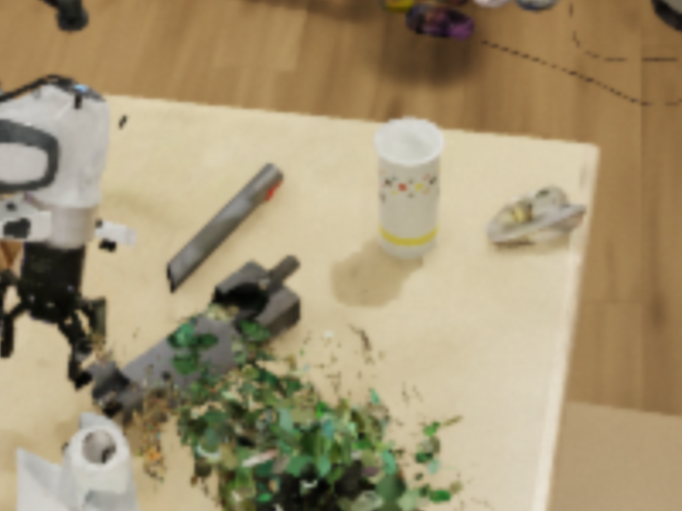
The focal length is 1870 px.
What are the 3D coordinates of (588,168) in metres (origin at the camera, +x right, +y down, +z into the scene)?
(0.343, -0.121, 2.617)

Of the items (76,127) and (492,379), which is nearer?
(76,127)

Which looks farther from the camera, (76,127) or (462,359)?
(462,359)

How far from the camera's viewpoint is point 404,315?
95.42 inches

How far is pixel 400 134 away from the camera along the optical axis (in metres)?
2.448

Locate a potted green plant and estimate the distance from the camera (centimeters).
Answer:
(294, 478), 212.3 centimeters

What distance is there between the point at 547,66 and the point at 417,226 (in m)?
1.561

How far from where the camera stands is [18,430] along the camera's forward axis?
2297mm

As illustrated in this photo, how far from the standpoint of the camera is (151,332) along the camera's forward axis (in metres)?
2.411

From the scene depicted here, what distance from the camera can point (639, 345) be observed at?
3.371m

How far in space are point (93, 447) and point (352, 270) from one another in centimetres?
63.2

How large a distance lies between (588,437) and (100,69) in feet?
5.578

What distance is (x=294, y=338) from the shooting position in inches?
94.40

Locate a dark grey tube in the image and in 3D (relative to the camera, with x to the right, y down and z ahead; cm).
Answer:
(243, 206), at (-13.3, -6.8, 254.3)

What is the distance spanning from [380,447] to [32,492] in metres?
0.411

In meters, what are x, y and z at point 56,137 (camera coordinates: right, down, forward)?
(-0.316, -0.130, 2.055)

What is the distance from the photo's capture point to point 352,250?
2.510 meters

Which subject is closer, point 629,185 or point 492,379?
point 492,379

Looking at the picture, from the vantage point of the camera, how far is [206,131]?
2692 millimetres
